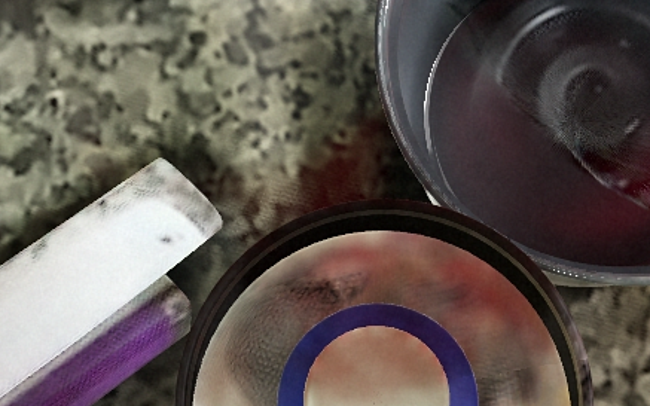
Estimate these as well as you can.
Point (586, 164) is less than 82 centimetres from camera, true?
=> Yes
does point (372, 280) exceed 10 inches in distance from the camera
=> No
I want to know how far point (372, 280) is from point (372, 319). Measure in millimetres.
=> 20 millimetres
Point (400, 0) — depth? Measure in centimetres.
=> 32.5 centimetres
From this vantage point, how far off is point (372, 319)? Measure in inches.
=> 5.7 inches
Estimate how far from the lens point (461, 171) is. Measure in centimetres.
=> 37.5 centimetres
